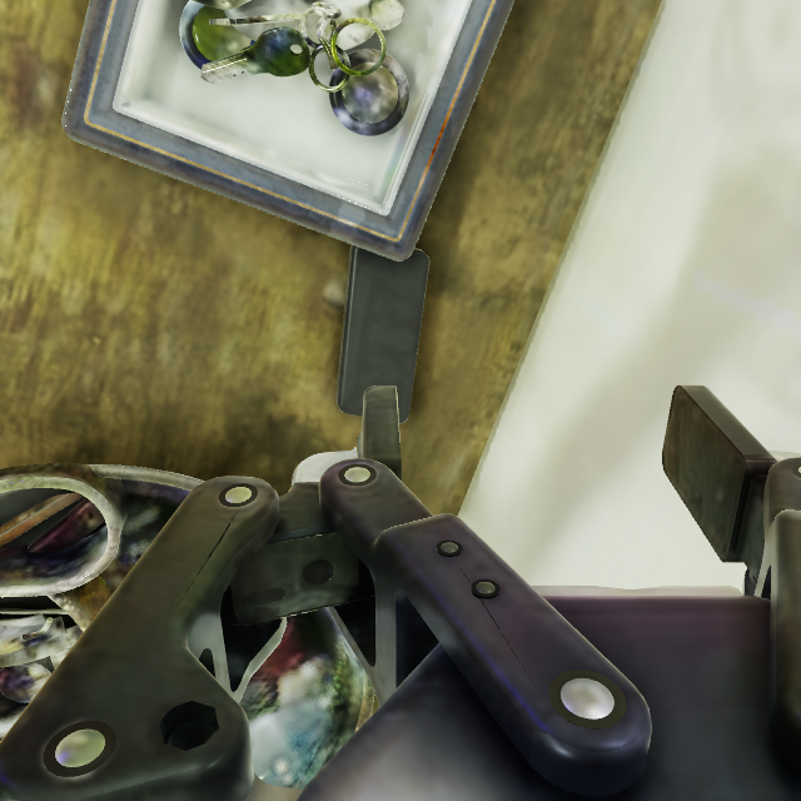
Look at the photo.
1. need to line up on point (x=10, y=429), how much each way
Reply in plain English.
Roughly 23.0 cm left and 9.8 cm down.
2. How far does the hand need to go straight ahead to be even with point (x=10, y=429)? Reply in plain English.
Close to 19.6 cm.
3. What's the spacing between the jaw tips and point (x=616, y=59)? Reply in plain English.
I'd put it at 27.5 cm.
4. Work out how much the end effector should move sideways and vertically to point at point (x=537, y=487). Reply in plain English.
4.2 cm right and 11.8 cm down in the gripper frame.
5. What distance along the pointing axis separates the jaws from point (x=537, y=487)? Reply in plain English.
16.8 cm ahead.
